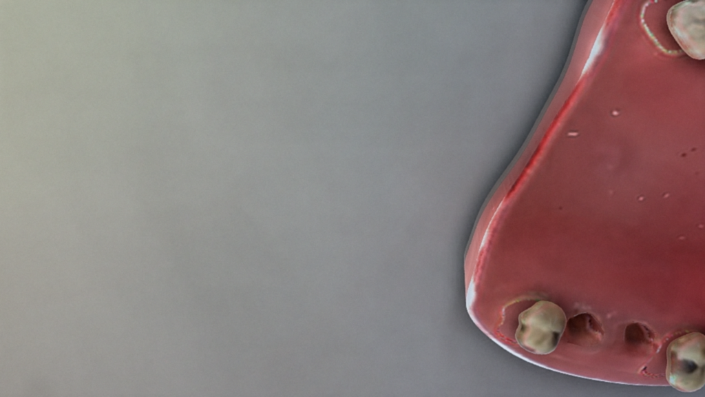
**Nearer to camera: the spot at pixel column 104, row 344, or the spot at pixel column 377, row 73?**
The spot at pixel column 377, row 73

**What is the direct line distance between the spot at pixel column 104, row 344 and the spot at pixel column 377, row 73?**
~9.3 cm

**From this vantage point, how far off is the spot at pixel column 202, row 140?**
~16.8 cm

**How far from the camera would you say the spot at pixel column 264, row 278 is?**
~17.8 cm

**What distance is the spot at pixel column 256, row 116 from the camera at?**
~16.5 cm

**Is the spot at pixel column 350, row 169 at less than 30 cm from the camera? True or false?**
True

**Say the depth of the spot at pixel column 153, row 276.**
~18.1 cm

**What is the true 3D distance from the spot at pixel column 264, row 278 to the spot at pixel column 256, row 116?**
~3.8 cm

